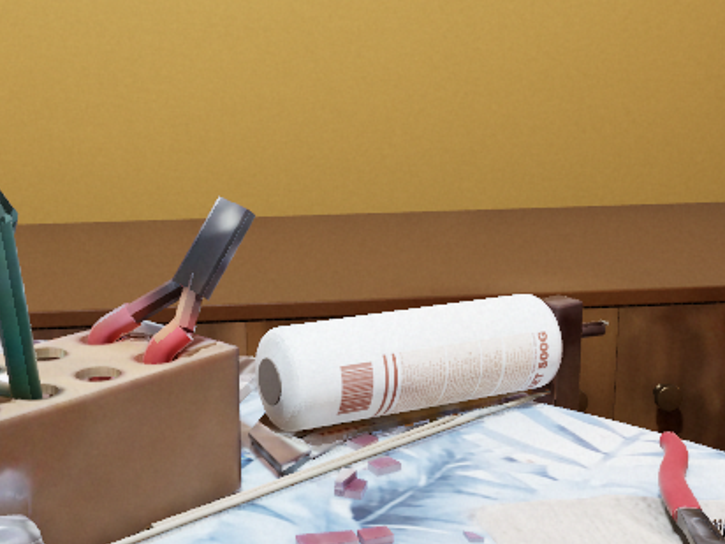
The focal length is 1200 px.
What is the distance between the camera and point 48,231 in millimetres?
1696

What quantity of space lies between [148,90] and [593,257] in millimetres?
682

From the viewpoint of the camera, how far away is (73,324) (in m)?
1.293

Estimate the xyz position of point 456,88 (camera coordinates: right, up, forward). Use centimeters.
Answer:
(14.0, 27.5, 181.2)

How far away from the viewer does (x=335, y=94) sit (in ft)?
5.854

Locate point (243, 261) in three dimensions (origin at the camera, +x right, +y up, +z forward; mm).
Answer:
(-151, 13, 1515)

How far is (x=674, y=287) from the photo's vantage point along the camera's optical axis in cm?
139.5

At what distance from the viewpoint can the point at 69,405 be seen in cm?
53.6

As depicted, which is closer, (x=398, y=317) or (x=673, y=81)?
(x=398, y=317)

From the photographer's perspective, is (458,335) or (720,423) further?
(720,423)

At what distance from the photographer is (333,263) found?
4.943 ft

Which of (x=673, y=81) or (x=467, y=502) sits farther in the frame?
(x=673, y=81)

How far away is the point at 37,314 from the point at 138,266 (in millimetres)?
221

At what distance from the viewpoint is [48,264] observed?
4.902ft

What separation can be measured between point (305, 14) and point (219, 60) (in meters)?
0.143

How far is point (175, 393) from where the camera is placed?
585 millimetres

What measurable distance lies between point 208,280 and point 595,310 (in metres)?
0.862
